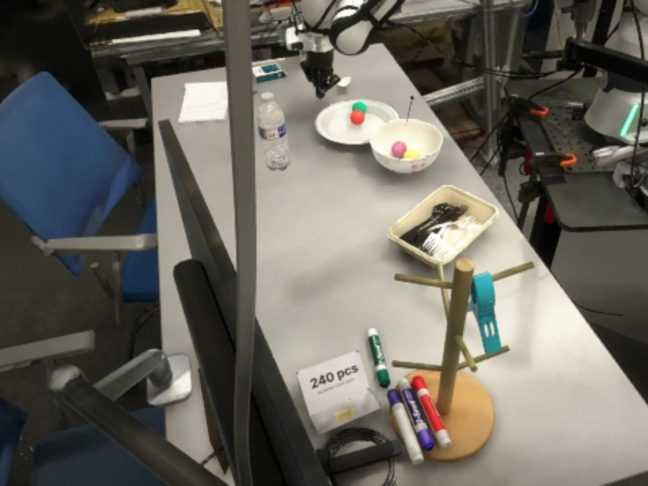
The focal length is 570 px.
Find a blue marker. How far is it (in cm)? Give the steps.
Pixel: (420, 428)
Endpoints: (401, 378), (430, 450)
Apparent span = sqrt((430 - 401)^2 + (450 - 378)^2) = 78 px
Real span: about 12.5 cm
Distance from the camera = focal length * real span / apparent span = 570 * 12.5 / 78 = 91.3 cm
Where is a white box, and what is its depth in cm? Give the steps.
Pixel: (323, 398)
Endpoints: (303, 404), (366, 382)
Apparent span = sqrt((366 - 303)^2 + (404 - 382)^2) = 67 px
Real span: about 10.7 cm
Distance from the camera = focal length * real span / apparent span = 570 * 10.7 / 67 = 91.0 cm
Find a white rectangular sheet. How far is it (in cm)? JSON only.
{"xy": [204, 103], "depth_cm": 166.2}
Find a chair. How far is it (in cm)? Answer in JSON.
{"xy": [61, 166], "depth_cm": 151.6}
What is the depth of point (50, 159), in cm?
148.5
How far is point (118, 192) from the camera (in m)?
1.694
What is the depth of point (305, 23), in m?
1.406
